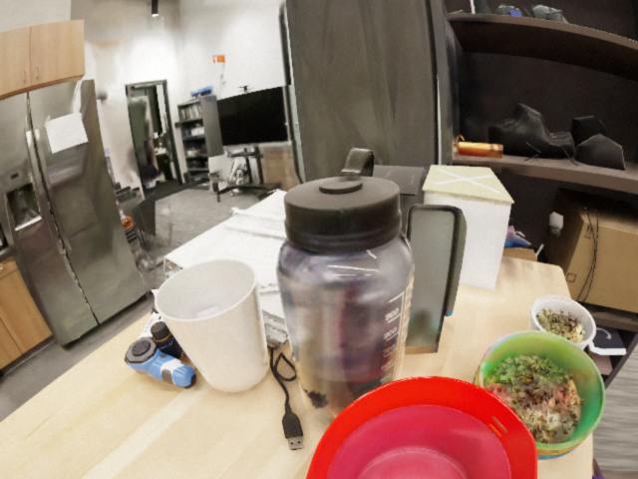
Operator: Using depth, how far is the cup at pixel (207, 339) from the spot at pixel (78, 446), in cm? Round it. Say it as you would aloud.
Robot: twenty-two centimetres
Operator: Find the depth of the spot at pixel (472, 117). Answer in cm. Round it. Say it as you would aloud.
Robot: ninety-four centimetres
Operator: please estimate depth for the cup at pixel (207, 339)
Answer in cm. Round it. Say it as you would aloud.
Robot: twenty-two centimetres
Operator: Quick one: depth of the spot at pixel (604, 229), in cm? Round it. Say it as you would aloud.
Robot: fifty-one centimetres
